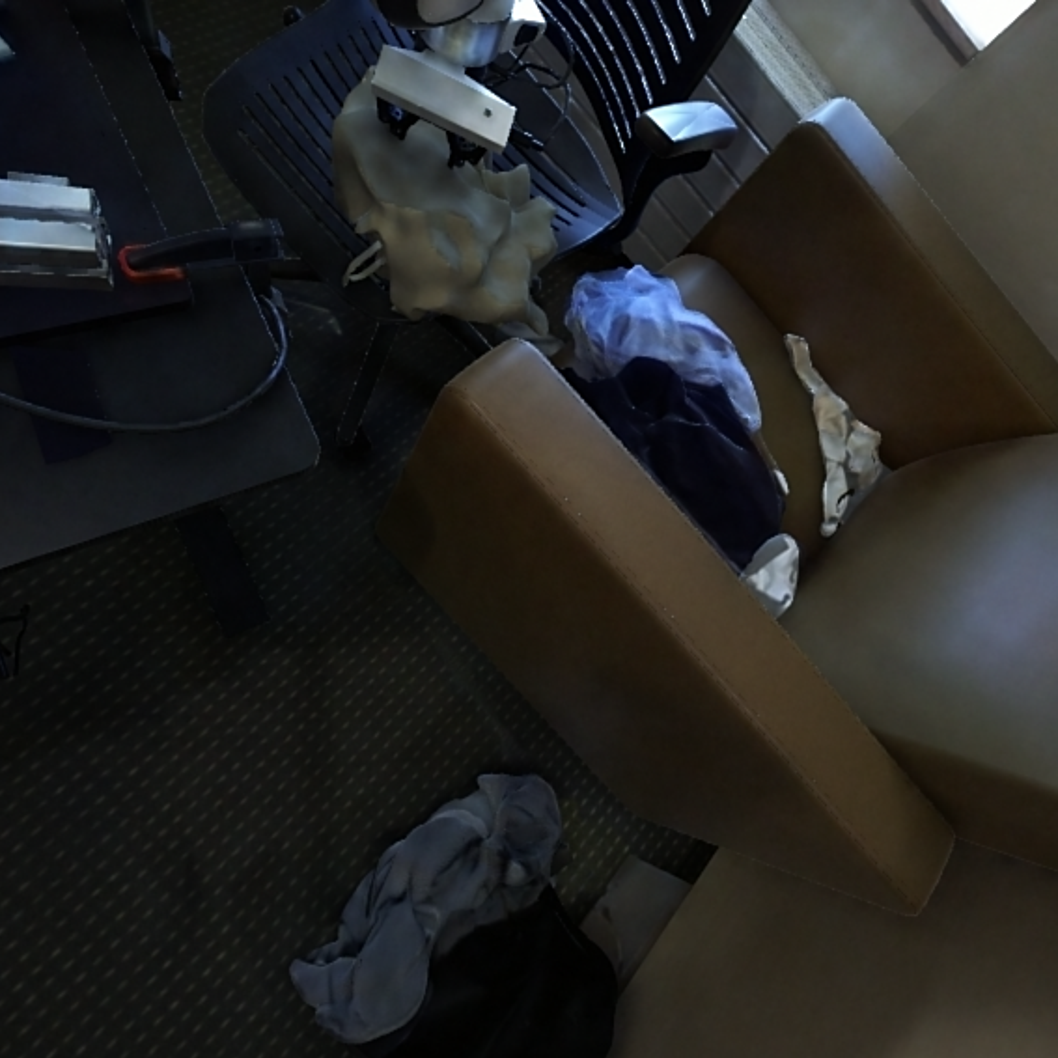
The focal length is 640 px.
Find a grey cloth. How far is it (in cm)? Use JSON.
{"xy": [353, 1002], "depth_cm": 95.9}
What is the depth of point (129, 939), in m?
0.961
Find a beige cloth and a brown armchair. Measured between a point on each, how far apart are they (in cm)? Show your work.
Beige cloth: pixel (497, 239), depth ≈ 77.8 cm
Brown armchair: pixel (965, 611), depth ≈ 70.6 cm
Gap in the image plane ≈ 68.7 cm
Depth gap = 77.8 − 70.6 = 7.2 cm
Distance = √(gap in the image plane² + depth gap²) = √(68.7² + 7.2²) = 69.1 cm
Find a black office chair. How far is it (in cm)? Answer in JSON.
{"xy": [226, 107], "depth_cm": 79.0}
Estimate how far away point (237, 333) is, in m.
0.471
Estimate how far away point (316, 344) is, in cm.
126.6
